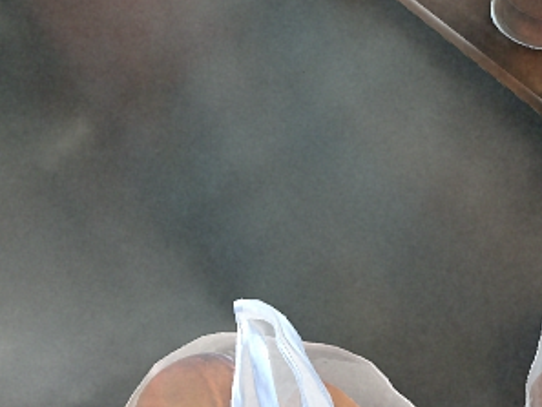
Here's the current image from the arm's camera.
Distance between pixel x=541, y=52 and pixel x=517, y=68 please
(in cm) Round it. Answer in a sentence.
The Euclidean distance from pixel x=541, y=52 to pixel x=517, y=68 measures 3 cm.
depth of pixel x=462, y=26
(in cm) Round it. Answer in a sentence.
The camera sees pixel x=462, y=26 at a depth of 43 cm.
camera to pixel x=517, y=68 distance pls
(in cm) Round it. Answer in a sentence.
The range from the camera to pixel x=517, y=68 is 40 cm.
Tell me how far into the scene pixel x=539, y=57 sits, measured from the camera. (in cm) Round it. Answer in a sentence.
Measured from the camera, pixel x=539, y=57 is 41 cm away.
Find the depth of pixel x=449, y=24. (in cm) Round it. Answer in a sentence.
Seen from the camera, pixel x=449, y=24 lies at a depth of 43 cm.
